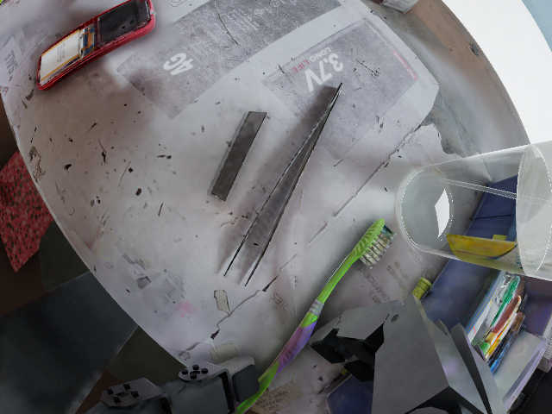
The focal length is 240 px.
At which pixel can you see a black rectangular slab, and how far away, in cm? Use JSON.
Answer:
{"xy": [113, 28], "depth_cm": 11.5}

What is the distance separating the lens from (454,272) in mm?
149

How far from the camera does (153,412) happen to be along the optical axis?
0.073 meters

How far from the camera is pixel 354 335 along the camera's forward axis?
0.312ft

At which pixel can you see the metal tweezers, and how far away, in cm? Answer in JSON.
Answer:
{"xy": [297, 179], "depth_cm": 13.9}

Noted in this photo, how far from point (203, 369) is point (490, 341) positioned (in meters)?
0.304

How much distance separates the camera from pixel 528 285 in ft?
0.616

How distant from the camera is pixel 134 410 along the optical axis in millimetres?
66

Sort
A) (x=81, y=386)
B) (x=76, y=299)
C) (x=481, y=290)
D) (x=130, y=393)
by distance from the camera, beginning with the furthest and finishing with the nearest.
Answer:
(x=76, y=299) → (x=81, y=386) → (x=481, y=290) → (x=130, y=393)

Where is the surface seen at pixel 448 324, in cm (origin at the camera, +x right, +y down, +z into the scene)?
(11.3, 7.7, 11.7)

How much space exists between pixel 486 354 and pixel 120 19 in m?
0.496

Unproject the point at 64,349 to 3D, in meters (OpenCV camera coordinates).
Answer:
(-0.265, 0.179, 0.180)

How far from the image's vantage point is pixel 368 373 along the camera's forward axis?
120mm

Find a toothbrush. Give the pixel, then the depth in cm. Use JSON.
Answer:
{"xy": [380, 235], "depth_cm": 14.5}

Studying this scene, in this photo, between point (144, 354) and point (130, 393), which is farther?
point (144, 354)

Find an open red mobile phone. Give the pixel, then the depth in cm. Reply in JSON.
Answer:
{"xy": [85, 42], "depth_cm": 11.4}

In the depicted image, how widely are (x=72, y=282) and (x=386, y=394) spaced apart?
0.436m

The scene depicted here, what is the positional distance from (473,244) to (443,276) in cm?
8.0

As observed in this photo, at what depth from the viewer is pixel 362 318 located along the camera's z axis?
0.338 ft

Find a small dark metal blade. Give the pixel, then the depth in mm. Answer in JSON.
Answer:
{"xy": [235, 163], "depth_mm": 141}

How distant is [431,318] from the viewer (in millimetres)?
135

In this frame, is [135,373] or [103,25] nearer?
[103,25]
